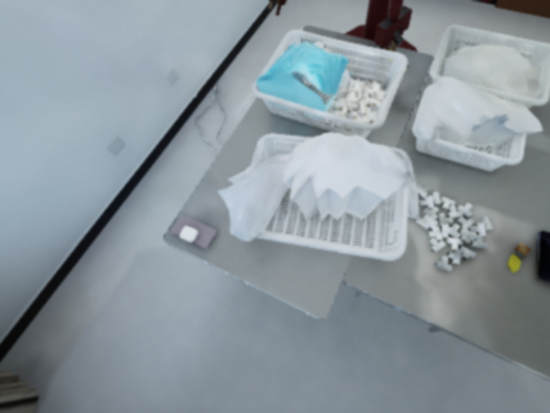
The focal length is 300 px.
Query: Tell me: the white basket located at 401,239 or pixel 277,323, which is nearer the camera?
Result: The white basket located at 401,239.
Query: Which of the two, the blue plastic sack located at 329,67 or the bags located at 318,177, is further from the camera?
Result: The blue plastic sack.
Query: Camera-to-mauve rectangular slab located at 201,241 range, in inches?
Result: 40.0 inches.
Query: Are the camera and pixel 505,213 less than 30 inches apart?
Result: Nope.
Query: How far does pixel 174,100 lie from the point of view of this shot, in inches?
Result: 82.1 inches.
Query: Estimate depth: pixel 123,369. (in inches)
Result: 62.9 inches.
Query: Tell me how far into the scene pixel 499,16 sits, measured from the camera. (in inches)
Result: 92.9 inches.
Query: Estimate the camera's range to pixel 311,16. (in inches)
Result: 102.7 inches.
